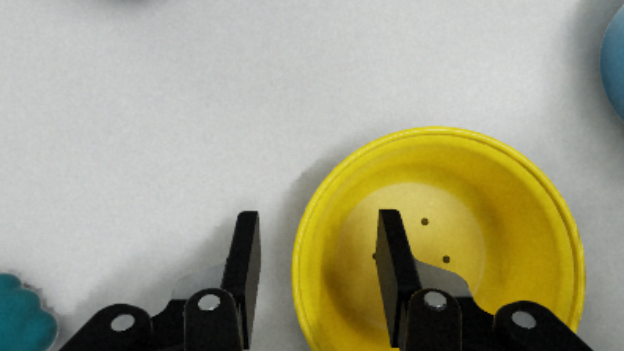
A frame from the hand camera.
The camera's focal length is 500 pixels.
depth from camera for point (159, 81)
[centimetres]
19.0 cm.
Give me the depth of point (242, 21). [centimetres]
19.2 cm.
So how far away from us is point (462, 271) in this picture in centimetres?
18.8 cm.
Let me know the depth of point (40, 126). [centimetres]
18.9 cm.
